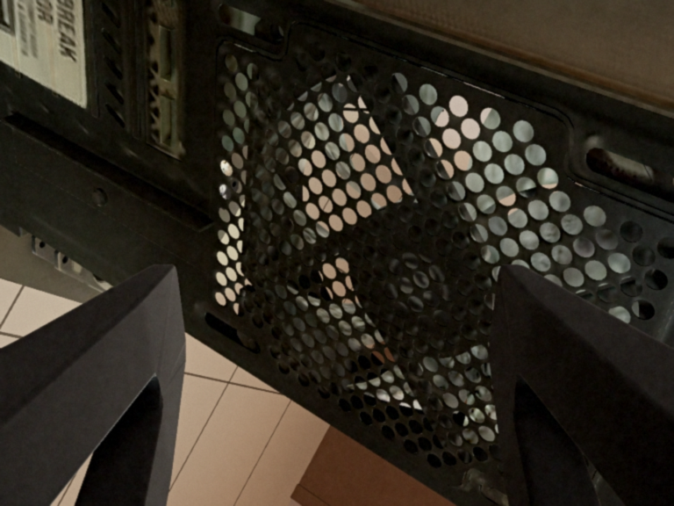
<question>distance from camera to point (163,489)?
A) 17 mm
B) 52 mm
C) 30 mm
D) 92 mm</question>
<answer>D) 92 mm</answer>
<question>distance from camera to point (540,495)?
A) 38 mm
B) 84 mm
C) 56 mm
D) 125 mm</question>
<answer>B) 84 mm</answer>
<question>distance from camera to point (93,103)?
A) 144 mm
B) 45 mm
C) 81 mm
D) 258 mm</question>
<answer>D) 258 mm</answer>
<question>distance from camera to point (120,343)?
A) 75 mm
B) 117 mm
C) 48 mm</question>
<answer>A) 75 mm</answer>
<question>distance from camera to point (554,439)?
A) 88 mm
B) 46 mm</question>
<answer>A) 88 mm</answer>
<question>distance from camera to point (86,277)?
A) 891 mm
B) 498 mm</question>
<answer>B) 498 mm</answer>
